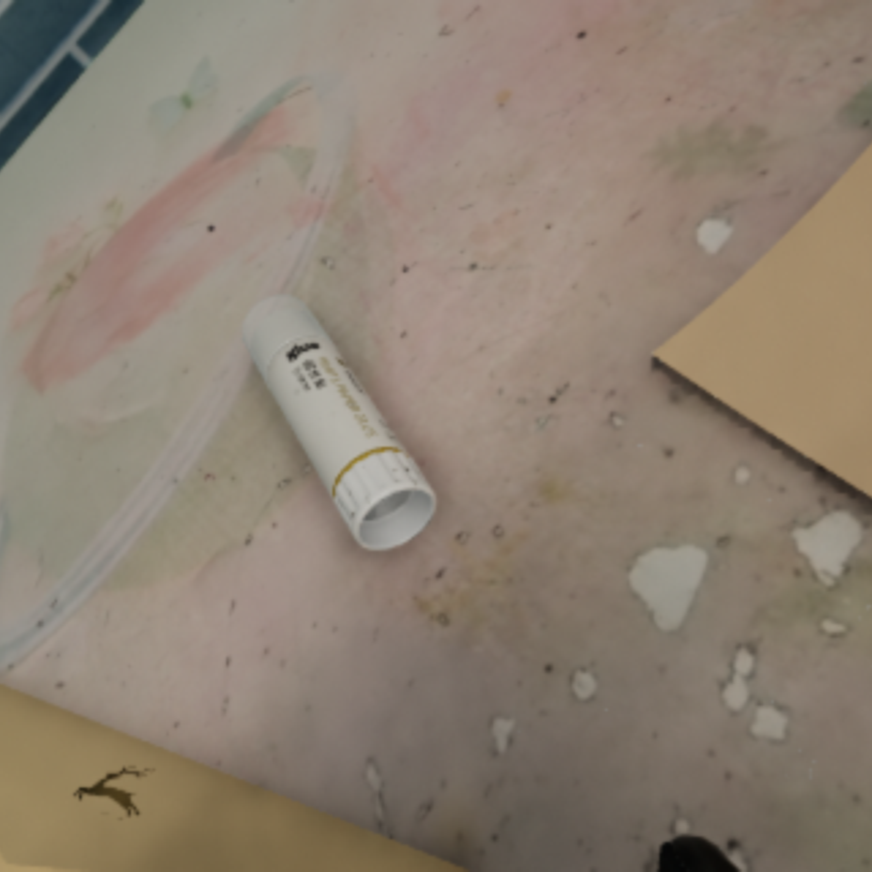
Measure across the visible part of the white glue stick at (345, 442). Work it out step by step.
True size ≈ 2.4 cm
Endpoints: (313, 462), (383, 420)
Size in the image = √((383 − 313)² + (462 − 420)²) = 82 px
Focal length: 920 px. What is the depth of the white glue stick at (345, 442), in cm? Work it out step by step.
Distance from the camera = focal length × true size ÷ size in the image = 920 × 2.4 ÷ 82 = 26.9 cm
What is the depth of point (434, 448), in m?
0.273
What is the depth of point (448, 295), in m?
0.297
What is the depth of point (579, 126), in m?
0.299
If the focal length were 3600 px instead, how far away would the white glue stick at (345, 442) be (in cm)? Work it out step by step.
Distance from the camera = focal length × true size ÷ size in the image = 3600 × 2.4 ÷ 82 = 105.4 cm
